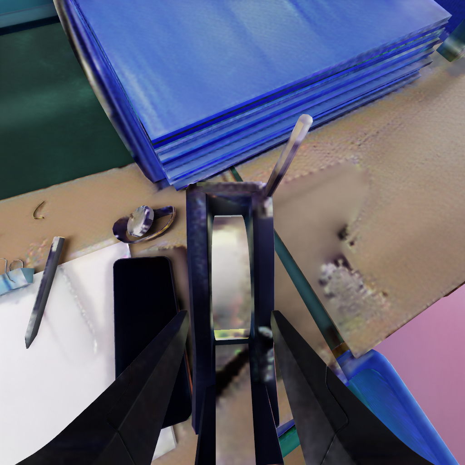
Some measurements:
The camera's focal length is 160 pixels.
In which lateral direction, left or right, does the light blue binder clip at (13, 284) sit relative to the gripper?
Left
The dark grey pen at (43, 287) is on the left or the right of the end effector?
Left
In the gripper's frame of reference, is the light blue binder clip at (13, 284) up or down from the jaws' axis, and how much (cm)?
Down 3.8 cm
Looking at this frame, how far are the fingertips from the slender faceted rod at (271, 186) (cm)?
8.9 cm
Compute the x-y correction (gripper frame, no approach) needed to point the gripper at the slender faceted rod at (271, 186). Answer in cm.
Right 2.9 cm, up 7.1 cm
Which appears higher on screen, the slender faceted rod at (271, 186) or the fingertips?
The slender faceted rod at (271, 186)
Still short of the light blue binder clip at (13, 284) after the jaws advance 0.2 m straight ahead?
No
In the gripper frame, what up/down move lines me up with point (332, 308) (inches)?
Down 3.1 in
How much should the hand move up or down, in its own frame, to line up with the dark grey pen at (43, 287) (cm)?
Down 4.1 cm
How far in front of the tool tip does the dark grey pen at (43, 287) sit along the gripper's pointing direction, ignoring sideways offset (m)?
0.076 m
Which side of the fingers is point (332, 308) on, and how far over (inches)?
Right 5.0 in
